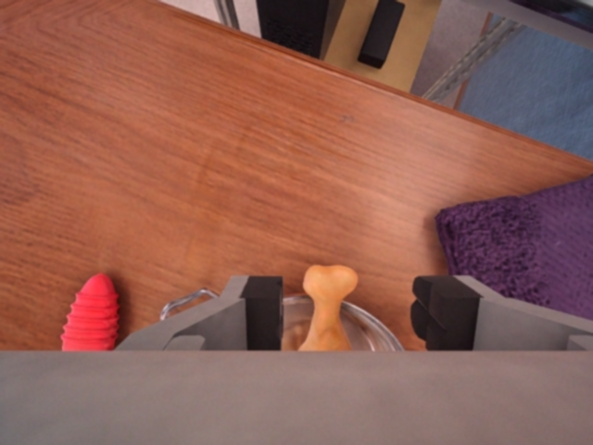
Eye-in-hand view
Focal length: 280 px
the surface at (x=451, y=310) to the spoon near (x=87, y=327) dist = 15.5 centimetres
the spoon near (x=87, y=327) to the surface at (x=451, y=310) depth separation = 6.8 centimetres
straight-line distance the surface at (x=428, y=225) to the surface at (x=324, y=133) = 7.7 centimetres
